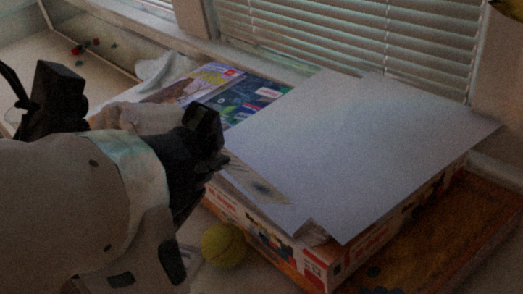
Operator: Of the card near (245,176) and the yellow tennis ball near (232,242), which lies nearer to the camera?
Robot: The card is nearer.
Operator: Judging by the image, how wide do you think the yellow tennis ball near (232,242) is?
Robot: I'd say 0.061 m.
